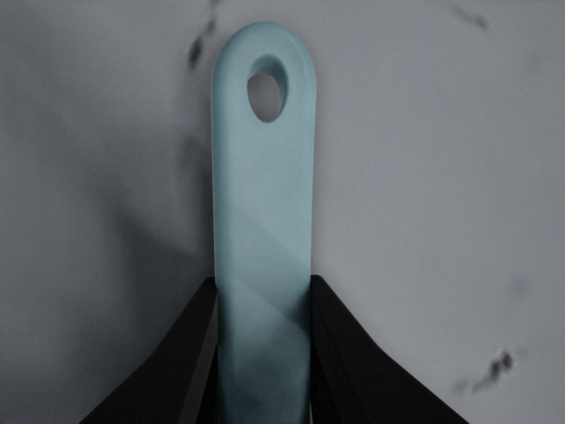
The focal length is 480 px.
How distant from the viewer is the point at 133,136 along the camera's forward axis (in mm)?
127

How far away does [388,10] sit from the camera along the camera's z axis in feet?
0.45

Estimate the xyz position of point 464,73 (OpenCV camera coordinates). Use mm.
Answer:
(51, -39, 135)

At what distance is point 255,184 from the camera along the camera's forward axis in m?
0.10

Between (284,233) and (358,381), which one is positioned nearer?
(358,381)

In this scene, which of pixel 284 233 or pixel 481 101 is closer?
pixel 284 233

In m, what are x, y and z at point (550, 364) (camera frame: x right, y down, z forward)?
(0.072, 0.041, 0.128)

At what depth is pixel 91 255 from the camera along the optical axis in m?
0.12

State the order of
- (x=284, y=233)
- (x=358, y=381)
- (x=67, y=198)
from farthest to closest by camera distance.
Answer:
(x=67, y=198), (x=284, y=233), (x=358, y=381)

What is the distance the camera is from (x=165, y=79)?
0.13 m

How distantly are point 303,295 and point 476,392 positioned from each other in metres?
0.06

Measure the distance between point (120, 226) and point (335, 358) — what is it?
0.239 ft

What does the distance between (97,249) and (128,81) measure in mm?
45

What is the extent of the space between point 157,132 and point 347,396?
0.09m

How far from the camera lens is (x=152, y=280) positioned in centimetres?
12.3

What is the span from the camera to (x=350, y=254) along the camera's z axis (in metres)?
0.13

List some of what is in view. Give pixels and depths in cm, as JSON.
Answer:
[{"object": "light blue spatula", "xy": [252, 238], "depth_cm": 9.8}]

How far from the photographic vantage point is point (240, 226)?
9.8 centimetres
